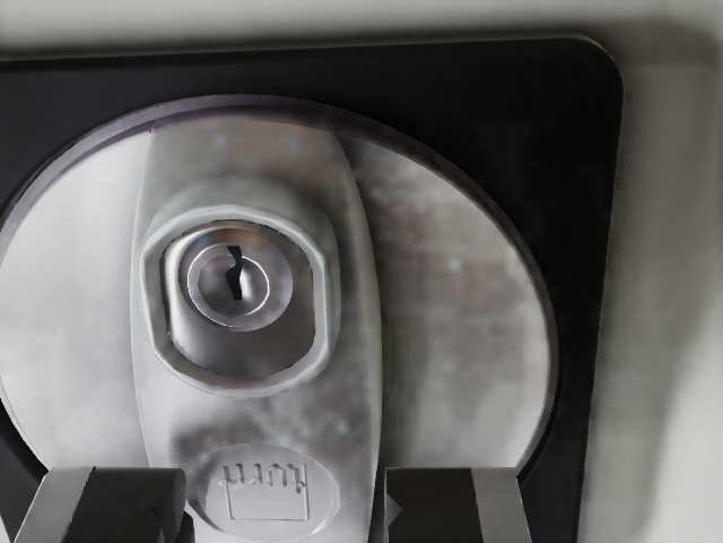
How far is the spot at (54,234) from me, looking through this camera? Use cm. about 9.7 cm
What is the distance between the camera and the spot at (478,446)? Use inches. about 4.4 in
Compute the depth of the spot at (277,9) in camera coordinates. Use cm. about 8.8 cm
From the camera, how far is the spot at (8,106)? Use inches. about 3.5 in
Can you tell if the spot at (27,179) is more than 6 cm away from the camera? yes
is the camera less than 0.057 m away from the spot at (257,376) no
